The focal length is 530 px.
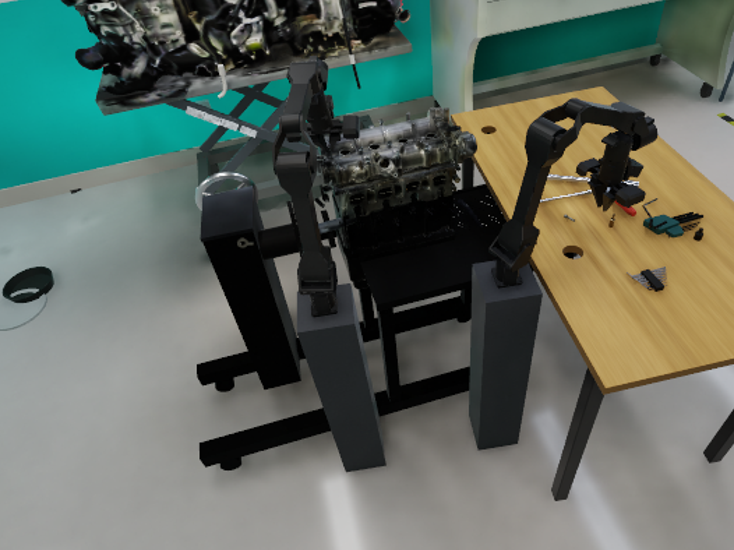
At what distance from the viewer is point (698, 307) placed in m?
1.16

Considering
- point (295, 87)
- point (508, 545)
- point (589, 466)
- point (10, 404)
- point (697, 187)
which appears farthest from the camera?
point (10, 404)

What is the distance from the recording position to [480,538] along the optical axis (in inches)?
62.10

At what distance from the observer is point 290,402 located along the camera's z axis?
2.02m

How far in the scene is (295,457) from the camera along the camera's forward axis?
6.088 feet

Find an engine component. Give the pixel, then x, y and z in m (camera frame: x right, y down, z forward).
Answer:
(433, 136), at (0.189, -0.392, 1.488)

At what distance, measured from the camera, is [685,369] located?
1052mm

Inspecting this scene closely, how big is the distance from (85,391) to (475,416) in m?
1.57

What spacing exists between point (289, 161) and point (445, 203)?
630mm

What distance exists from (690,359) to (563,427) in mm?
812

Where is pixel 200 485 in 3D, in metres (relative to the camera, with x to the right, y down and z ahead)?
(-0.574, 0.726, 1.830)

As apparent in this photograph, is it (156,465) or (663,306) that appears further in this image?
(156,465)

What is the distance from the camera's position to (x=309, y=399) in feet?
6.62

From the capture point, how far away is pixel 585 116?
1.05 metres

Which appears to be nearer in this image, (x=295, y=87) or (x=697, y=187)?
(x=295, y=87)

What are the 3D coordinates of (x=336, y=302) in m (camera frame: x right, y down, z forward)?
(-0.073, 0.068, 1.305)

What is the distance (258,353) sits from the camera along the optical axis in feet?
5.95

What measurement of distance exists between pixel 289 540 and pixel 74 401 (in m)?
1.11

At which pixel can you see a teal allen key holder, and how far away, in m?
(659, 225), 1.331 m
